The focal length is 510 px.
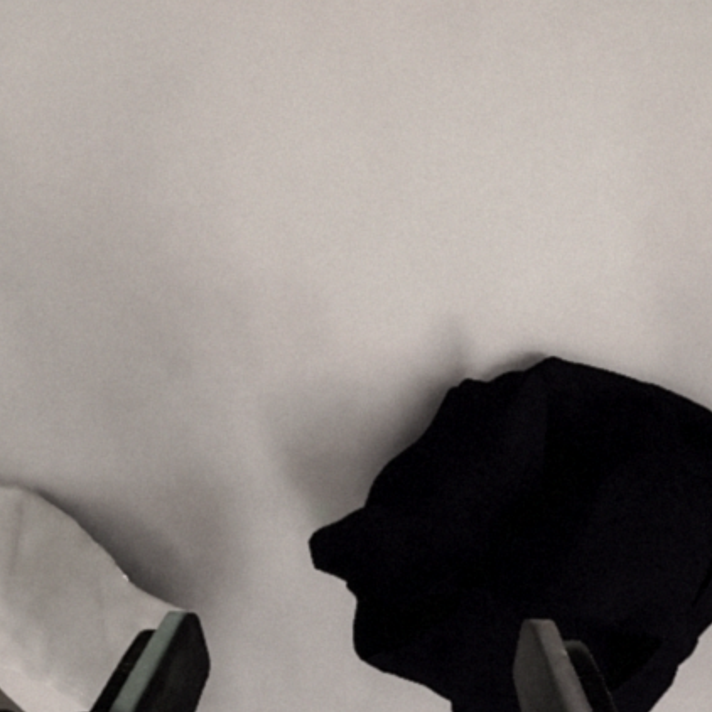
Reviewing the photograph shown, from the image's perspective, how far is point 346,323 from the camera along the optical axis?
259 mm

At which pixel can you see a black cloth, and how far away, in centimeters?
(621, 466), 17.0 centimeters

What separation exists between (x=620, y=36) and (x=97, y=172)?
1.002ft

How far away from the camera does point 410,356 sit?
10.19 inches

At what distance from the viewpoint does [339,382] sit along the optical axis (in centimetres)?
26.5

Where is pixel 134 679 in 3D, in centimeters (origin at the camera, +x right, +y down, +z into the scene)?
(-4.6, 6.4, 8.1)

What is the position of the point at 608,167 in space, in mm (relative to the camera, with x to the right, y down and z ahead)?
(131, -101, 230)

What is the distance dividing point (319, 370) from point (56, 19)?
0.290m

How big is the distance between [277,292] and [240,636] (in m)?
0.233

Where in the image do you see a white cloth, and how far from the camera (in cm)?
[43, 630], 25.4 cm

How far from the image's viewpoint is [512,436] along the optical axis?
18.2 centimetres

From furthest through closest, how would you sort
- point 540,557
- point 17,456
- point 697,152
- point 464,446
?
point 17,456 > point 697,152 > point 464,446 > point 540,557

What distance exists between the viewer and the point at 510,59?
8.85 inches

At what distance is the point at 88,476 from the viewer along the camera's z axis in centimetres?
29.2

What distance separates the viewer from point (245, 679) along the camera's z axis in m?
0.314

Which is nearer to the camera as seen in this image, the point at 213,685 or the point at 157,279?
the point at 157,279

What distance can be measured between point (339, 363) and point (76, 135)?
210 mm

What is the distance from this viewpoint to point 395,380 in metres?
0.262

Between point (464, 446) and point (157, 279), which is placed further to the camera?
point (157, 279)
